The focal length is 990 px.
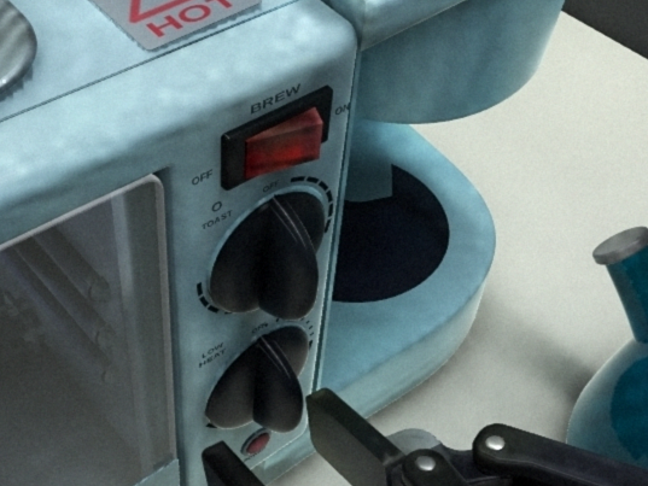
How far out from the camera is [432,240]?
39.9 centimetres

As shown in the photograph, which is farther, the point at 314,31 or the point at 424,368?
the point at 424,368

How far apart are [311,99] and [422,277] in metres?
0.172

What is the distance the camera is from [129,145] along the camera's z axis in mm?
196

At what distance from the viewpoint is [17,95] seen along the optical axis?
0.647 ft

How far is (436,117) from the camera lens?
11.61 inches

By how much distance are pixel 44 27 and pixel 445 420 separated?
0.792 ft

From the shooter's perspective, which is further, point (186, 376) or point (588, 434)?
point (588, 434)

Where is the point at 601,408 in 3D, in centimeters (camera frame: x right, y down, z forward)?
(10.3, 6.1, 36.3)

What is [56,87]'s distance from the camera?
0.656 ft

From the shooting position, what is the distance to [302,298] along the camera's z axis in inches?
9.65

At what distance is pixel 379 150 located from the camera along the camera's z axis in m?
0.433

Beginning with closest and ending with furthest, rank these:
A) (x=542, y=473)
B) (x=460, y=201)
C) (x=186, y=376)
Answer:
(x=542, y=473) < (x=186, y=376) < (x=460, y=201)

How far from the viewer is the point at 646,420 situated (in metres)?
0.339

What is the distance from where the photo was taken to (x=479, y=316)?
0.432m

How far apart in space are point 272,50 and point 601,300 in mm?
275

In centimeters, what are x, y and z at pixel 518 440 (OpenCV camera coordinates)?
(5.0, 5.1, 25.0)

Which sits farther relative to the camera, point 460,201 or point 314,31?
point 460,201

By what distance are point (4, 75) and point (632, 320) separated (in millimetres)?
253

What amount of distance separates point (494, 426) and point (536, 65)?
0.394ft

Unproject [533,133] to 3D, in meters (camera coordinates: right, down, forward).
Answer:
(0.110, -0.058, 0.519)

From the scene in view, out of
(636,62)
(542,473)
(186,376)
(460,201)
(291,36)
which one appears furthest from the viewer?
(636,62)

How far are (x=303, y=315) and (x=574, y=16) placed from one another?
68.7 cm
